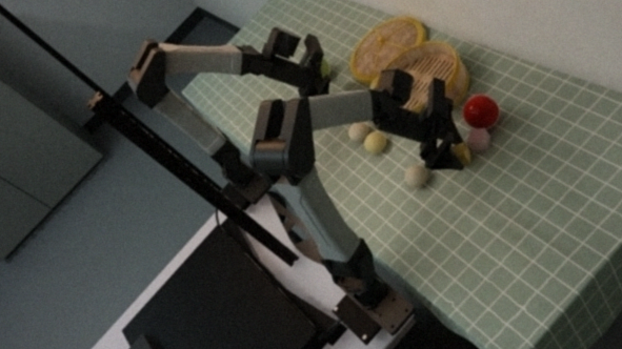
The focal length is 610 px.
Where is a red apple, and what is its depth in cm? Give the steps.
Position in the image: (476, 111)
Endpoints: (463, 111), (499, 111)
Size in pixels = 499 - 463 = 36 px
True size ≈ 7.5 cm
Depth = focal length · true size / size in pixels = 610 · 7.5 / 36 = 127.1 cm
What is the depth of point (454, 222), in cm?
123.9
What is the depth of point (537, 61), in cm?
134.3
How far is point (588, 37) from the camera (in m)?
1.127
